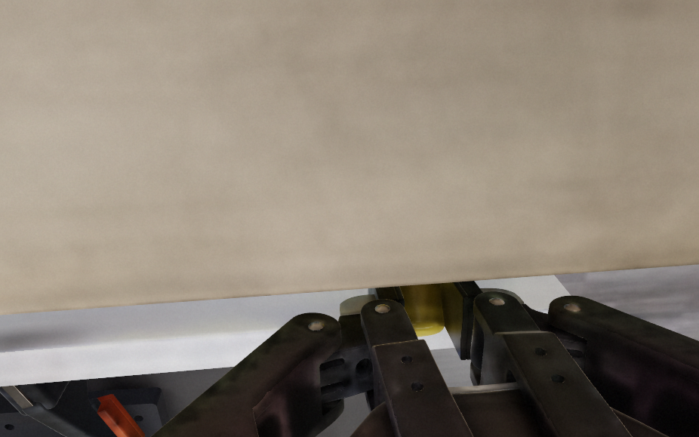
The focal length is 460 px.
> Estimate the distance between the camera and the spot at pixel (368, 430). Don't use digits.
Three inches.
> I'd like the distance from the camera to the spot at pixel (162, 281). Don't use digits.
Four inches.
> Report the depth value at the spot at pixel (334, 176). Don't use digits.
Four inches.
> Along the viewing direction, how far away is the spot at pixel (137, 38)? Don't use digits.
Three inches.
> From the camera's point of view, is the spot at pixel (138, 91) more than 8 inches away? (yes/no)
No.
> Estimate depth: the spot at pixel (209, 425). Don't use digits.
Three inches.
